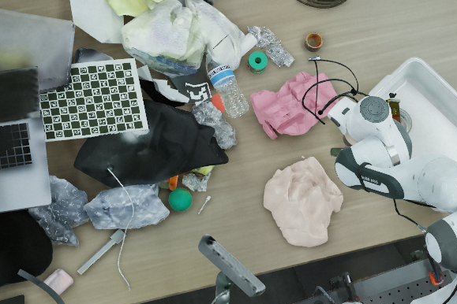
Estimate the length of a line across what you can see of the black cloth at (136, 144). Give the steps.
True span ≈ 35.0 cm
Opposite edges: (74, 163), (206, 125)
Apparent span = sqrt((206 - 74)^2 + (163 - 125)^2) = 137 px
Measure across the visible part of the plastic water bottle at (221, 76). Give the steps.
True span ≈ 17.2 cm
Opposite edges: (211, 55), (241, 114)
Apparent span = sqrt((241 - 211)^2 + (114 - 55)^2) = 66 px
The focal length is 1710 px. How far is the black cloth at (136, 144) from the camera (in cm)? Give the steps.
Distance = focal length * true span / apparent span = 1710 * 35.0 / 137 = 436.9 cm
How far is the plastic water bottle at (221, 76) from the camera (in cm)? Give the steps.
Distance = focal length * true span / apparent span = 1710 * 17.2 / 66 = 445.6 cm
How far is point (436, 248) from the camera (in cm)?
360.2
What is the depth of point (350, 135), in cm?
401.5
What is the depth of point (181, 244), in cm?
432.5
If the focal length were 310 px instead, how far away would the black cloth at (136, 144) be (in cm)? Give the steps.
Distance = focal length * true span / apparent span = 310 * 35.0 / 137 = 79.2 cm
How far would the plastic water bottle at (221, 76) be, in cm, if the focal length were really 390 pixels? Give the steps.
Distance = focal length * true span / apparent span = 390 * 17.2 / 66 = 101.6 cm
